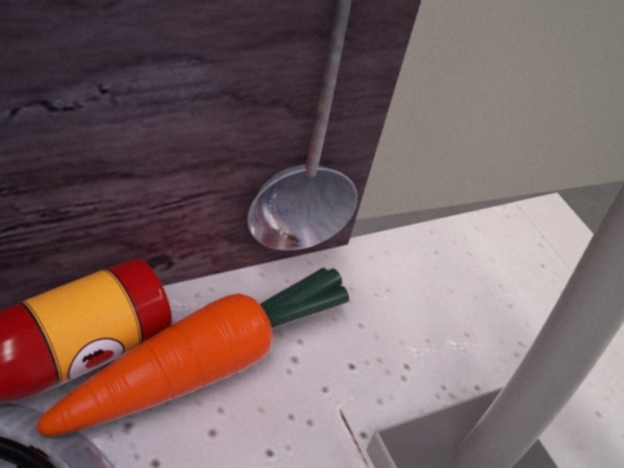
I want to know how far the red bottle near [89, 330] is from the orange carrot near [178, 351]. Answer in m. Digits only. 0.033
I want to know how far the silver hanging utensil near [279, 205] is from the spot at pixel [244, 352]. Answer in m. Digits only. 0.068
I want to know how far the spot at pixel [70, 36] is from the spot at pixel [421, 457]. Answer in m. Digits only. 0.189
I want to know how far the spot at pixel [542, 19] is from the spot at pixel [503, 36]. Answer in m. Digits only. 0.062
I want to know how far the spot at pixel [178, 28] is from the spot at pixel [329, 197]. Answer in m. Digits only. 0.106
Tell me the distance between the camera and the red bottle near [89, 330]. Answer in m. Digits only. 0.267
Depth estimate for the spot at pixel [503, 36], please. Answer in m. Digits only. 1.000
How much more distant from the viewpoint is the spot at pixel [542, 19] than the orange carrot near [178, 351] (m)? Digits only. 0.732
